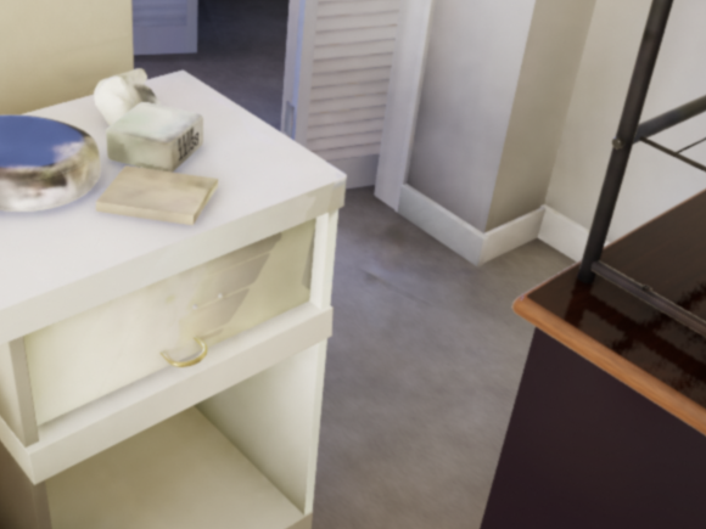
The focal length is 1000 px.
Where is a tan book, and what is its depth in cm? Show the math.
Position in the image: (183, 206)
Opposite edges: (107, 188), (206, 202)
Span in pixels = √((206 - 107)² + (202 - 188)²) = 100 px
Real span ≈ 11.3 cm
Depth = focal length · real span / span in pixels = 1000 · 11.3 / 100 = 113.0 cm
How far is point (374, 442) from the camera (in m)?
1.784
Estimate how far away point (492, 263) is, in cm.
226.6
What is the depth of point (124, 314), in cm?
109.5
